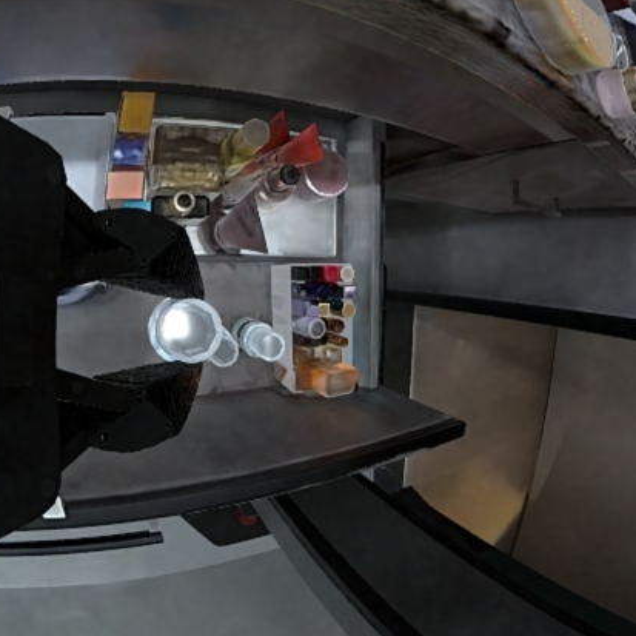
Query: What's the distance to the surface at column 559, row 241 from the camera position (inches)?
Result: about 24.0 in
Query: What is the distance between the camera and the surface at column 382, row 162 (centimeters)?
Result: about 47.3 cm
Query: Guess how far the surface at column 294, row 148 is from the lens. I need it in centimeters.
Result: about 41.0 cm
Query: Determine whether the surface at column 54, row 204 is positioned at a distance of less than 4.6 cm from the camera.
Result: nope
